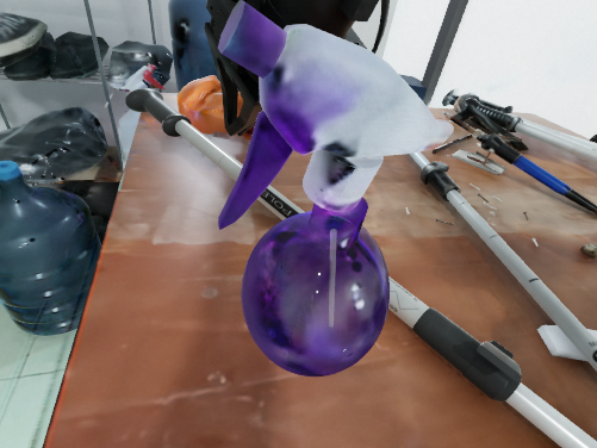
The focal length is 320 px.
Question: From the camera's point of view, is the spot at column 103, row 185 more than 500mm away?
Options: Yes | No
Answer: Yes

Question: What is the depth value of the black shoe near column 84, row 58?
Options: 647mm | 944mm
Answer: 944mm

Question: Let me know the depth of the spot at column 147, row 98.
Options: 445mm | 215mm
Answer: 445mm

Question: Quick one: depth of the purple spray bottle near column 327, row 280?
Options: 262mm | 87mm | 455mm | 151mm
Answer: 151mm

